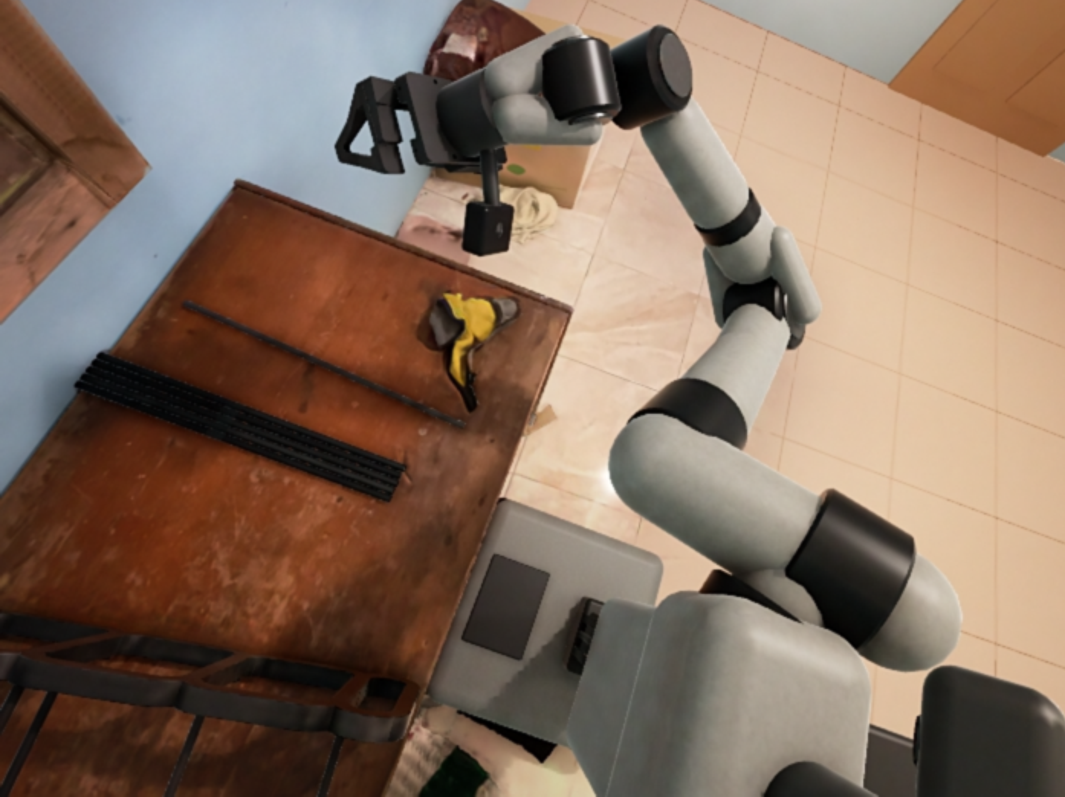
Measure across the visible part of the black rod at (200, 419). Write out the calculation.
Real span ≈ 46.1 cm
Endpoints: (81, 376), (394, 491)
Span in pixels = √((394 − 81)² + (491 − 376)²) = 333 px
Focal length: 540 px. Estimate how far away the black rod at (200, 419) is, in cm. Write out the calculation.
Depth = focal length × real span / span in pixels = 540 × 46.1 / 333 = 74.8 cm
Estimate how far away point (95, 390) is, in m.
0.755
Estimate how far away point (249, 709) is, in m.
0.520
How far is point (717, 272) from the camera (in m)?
0.592
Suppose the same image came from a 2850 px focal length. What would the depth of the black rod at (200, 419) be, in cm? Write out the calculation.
Depth = focal length × real span / span in pixels = 2850 × 46.1 / 333 = 394.5 cm
